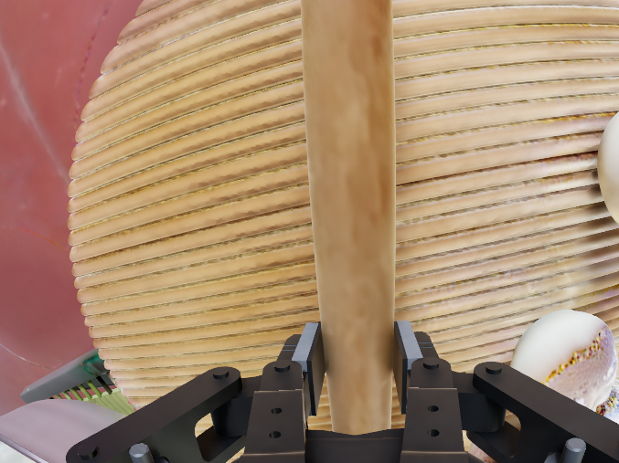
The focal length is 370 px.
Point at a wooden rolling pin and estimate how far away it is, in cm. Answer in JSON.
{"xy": [330, 46], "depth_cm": 9.2}
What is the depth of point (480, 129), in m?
0.142
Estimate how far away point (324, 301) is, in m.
0.129
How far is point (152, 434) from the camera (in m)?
0.071
